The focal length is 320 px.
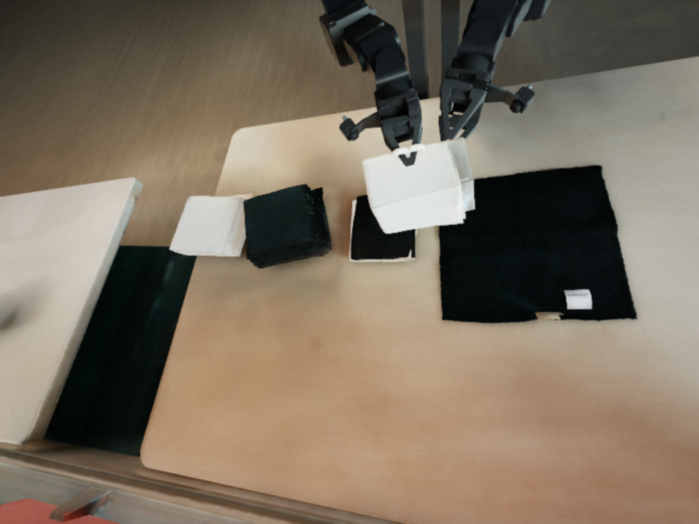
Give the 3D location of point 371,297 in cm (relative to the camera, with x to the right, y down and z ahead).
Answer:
(4.7, 7.3, 66.8)

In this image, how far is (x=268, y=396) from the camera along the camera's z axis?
64.7 cm

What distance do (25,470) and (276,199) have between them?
787mm

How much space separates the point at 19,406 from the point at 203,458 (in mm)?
557

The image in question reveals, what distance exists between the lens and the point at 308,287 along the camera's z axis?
0.72 m

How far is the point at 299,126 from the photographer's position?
0.92 m

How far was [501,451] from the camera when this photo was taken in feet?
1.68

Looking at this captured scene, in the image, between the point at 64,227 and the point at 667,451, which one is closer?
the point at 667,451

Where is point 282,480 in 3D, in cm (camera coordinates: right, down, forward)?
(-12.2, 39.8, 58.1)

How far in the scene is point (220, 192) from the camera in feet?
2.97

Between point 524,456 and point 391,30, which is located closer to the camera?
point 524,456

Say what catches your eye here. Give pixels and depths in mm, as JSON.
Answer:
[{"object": "folded white towel", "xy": [416, 185], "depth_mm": 524}, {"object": "folded black towel", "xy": [292, 221], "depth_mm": 686}]

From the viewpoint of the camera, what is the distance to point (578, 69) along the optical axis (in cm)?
160.9

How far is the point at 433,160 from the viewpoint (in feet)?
1.72

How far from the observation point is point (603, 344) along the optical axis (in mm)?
529

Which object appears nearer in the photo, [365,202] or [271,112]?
[365,202]

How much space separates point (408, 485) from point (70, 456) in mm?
787

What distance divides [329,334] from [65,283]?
823 mm
